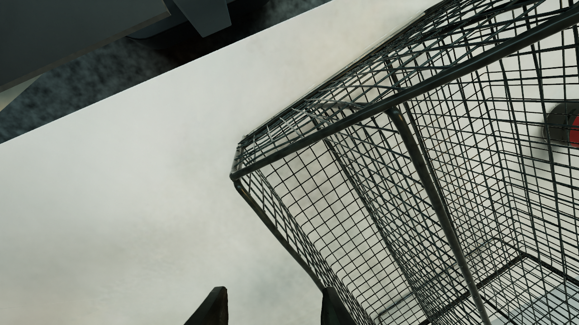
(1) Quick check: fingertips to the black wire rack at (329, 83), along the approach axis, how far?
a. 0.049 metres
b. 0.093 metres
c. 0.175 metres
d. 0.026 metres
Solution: b. 0.093 metres
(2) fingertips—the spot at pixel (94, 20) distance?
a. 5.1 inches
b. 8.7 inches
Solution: b. 8.7 inches
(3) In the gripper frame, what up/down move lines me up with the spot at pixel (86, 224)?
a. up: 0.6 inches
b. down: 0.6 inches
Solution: b. down: 0.6 inches
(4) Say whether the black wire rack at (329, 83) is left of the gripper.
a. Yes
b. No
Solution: b. No
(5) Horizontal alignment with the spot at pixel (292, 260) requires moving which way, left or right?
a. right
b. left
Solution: a. right
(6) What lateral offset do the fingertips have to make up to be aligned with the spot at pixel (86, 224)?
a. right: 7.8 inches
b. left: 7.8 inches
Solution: b. left: 7.8 inches
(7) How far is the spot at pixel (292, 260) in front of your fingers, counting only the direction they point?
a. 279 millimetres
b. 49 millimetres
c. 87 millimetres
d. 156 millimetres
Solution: d. 156 millimetres
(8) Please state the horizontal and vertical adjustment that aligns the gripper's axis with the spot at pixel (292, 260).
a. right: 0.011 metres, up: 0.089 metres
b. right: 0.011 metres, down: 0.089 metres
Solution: b. right: 0.011 metres, down: 0.089 metres
